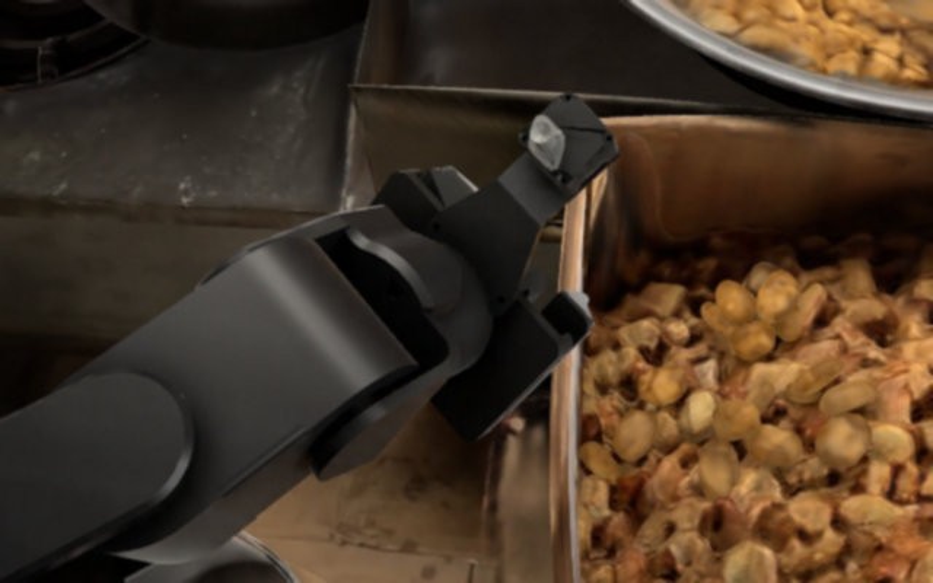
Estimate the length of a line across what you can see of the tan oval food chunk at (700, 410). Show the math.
Physical span ~ 3.2 cm
Edge pixels: (692, 437), (707, 390)
Apparent span = sqrt((707 - 692)**2 + (437 - 390)**2) = 49 px
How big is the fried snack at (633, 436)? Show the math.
Physical span ~ 3.4 cm
Edge pixels: (623, 458), (646, 412)
Apparent span = sqrt((646 - 623)**2 + (458 - 412)**2) = 51 px
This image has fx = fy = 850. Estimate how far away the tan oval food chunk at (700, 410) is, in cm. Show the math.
Distance = focal length * physical span / apparent span = 850 * 3.2 / 49 = 55.5 cm
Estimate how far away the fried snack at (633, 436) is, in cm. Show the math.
Distance = focal length * physical span / apparent span = 850 * 3.4 / 51 = 56.7 cm
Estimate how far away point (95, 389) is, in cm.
23.9
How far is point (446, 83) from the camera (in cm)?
71.8
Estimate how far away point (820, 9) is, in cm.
55.3
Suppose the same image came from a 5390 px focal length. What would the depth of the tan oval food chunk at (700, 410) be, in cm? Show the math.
Distance = focal length * physical span / apparent span = 5390 * 3.2 / 49 = 352.0 cm
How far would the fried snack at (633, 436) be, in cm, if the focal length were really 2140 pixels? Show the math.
Distance = focal length * physical span / apparent span = 2140 * 3.4 / 51 = 142.7 cm
